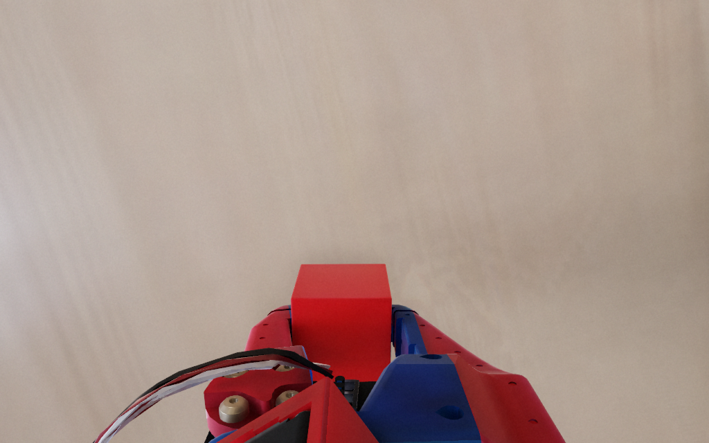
I'd like the distance from the camera to the spot at pixel (554,140). In centimeters, please. Reply in plain English.
I'd say 20.4 centimetres.

What distance separates the spot at pixel (468,132) from the camera, in centimeters? Reply in plain English.
Approximately 20.4 centimetres.

quick q: the spot at pixel (313,358) under 8.5 centimetres from the cam? Write 1 for yes and 0 for no.
0

Could you estimate how far the spot at pixel (484,137) is from the camera, in centimeters? Reply in plain English.
Around 20.4 centimetres.

